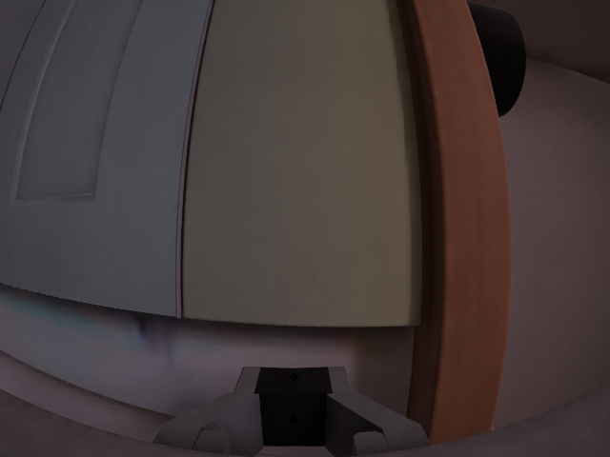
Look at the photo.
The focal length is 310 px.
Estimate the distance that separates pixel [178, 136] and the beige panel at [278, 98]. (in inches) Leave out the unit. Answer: 1.8
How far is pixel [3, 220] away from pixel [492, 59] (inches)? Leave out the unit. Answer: 13.2
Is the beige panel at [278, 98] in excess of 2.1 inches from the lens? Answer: yes
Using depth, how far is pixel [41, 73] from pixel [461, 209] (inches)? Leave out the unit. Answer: 10.5
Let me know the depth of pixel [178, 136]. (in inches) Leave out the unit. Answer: 4.8
